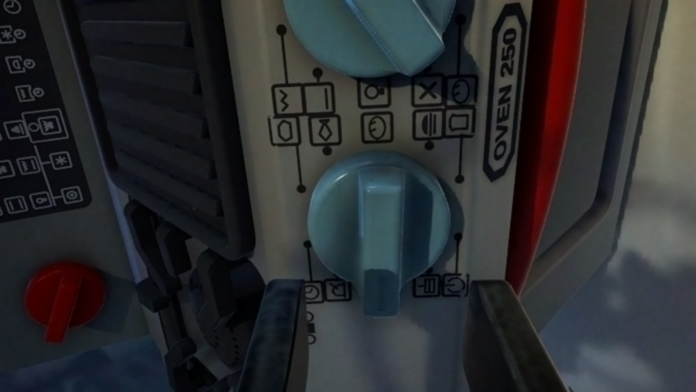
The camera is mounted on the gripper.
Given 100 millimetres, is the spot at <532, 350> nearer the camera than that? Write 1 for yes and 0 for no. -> 1
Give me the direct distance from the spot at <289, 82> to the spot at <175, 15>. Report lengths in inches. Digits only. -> 1.9
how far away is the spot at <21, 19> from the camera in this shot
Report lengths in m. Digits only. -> 0.230
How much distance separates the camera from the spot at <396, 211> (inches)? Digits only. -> 4.3
